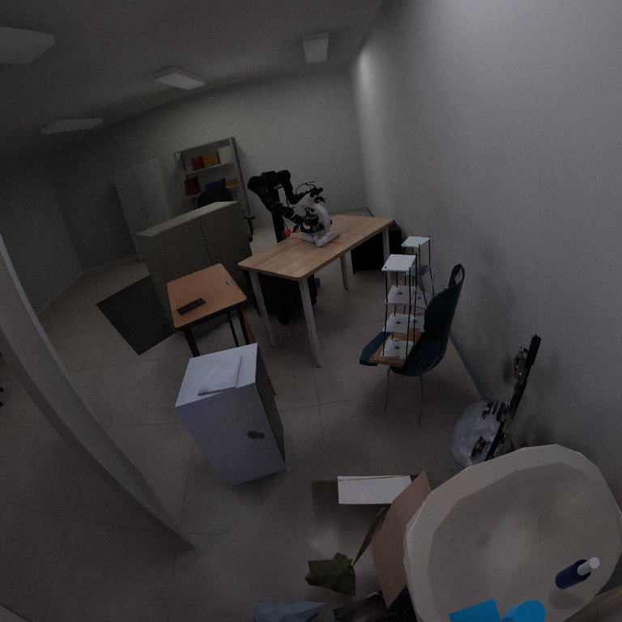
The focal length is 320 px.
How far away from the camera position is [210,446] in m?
1.29

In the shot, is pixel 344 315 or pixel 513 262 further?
pixel 344 315

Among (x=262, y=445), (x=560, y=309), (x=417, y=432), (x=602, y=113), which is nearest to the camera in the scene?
(x=602, y=113)

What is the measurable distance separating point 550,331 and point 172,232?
253.6cm

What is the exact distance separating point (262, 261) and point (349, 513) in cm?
161.9

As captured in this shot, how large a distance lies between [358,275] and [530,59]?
9.149ft

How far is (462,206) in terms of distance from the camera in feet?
5.55

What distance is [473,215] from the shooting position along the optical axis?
1568 mm

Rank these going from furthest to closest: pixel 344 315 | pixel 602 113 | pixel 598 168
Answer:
1. pixel 344 315
2. pixel 598 168
3. pixel 602 113

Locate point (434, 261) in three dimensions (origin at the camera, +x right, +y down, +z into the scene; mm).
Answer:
(996, -402, 2419)

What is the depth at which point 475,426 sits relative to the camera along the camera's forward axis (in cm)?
148.6

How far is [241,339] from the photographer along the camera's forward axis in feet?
8.86

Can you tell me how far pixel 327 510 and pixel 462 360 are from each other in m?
1.34

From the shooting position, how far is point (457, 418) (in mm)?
1637

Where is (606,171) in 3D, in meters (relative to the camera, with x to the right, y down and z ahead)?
(0.839, -0.397, 0.564)

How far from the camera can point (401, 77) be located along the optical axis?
2.12m

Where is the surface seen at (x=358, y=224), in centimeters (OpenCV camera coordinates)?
(38.5, -70.1, 250.8)

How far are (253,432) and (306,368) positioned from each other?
1.01 meters

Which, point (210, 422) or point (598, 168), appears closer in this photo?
point (598, 168)

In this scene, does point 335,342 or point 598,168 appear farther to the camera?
point 335,342

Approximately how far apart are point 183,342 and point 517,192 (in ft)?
9.17

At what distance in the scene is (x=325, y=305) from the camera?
297.2 centimetres

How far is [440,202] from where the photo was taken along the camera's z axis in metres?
2.03
